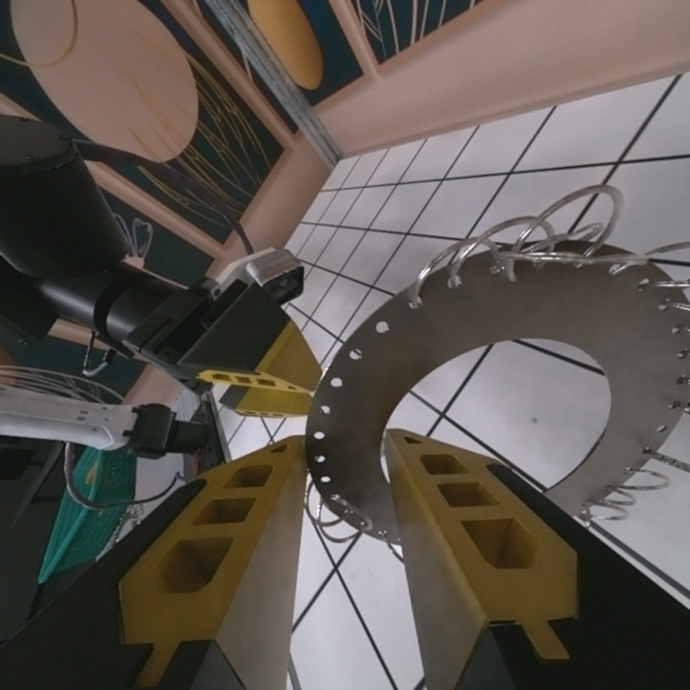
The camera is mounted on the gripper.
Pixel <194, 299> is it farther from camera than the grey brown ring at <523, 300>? Yes.
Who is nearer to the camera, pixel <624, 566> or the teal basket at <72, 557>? Pixel <624, 566>.
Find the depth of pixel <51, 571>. 57.4 cm.
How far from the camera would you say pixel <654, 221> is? 20.0 cm.
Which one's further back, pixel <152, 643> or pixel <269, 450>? Pixel <269, 450>.
